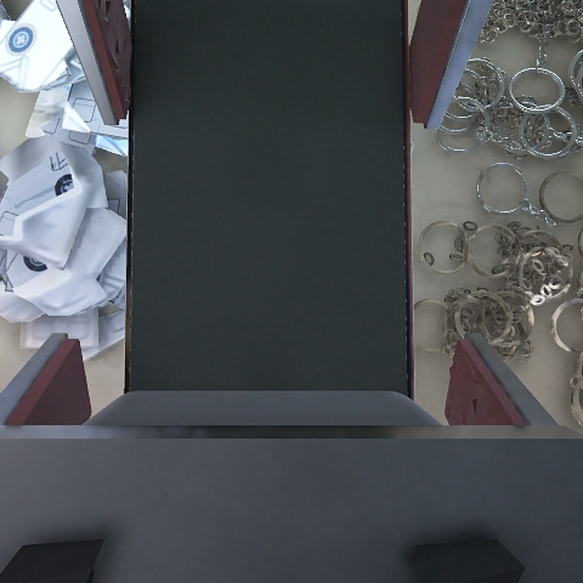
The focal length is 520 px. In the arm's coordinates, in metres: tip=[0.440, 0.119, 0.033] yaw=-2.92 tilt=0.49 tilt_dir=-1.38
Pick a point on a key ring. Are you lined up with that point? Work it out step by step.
Key ring: at (569, 145)
Where the gripper would land: (265, 374)
Error right in the image ~ 0.145 m
Error up in the image ~ 0.097 m
Image right, in the arm's axes = (cos(yaw), sin(yaw)) = (cos(-2.92), sin(-2.92)) = (-0.976, -0.220)
Image up, in the arm's axes = (-sin(yaw), cos(yaw)) = (0.220, -0.976)
Move = error right * image right + error up * image up = 0.145 * (-0.976, -0.220) + 0.097 * (0.220, -0.976) = (-0.120, -0.127) m
Target = tip + move = (0.440, 0.119) + (-0.120, -0.127) = (0.320, -0.008) m
Distance to move = sqrt((-0.120)**2 + (-0.127)**2) = 0.175 m
Lined up (within 0.02 m)? 0.175 >= 0.02, so no
